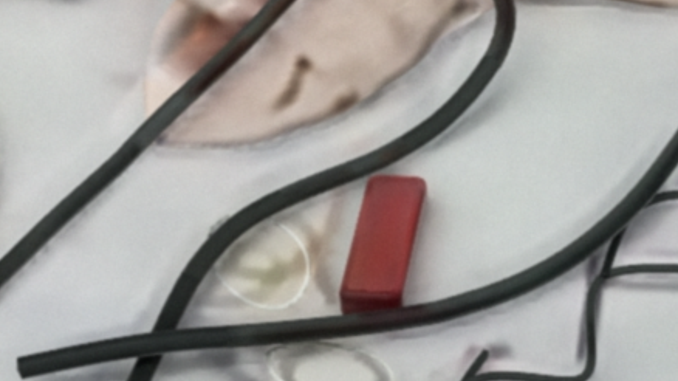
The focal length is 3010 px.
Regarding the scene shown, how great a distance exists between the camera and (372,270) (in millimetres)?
956

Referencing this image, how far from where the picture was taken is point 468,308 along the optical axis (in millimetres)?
948

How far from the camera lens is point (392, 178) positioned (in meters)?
0.991

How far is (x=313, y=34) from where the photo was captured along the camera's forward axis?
41.30 inches

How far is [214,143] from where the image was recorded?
40.54 inches

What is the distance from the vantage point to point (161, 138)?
3.395 feet
